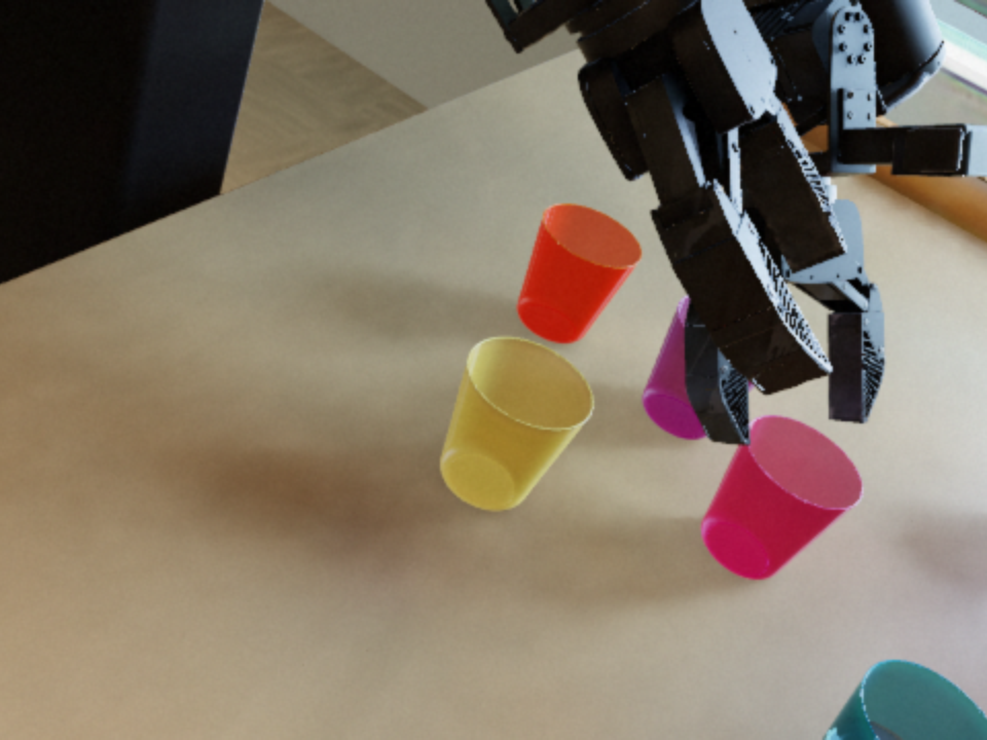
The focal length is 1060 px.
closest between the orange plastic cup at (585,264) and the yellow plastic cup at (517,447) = The yellow plastic cup.
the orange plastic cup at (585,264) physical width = 6.7 centimetres.
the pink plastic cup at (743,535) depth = 64.1 centimetres.
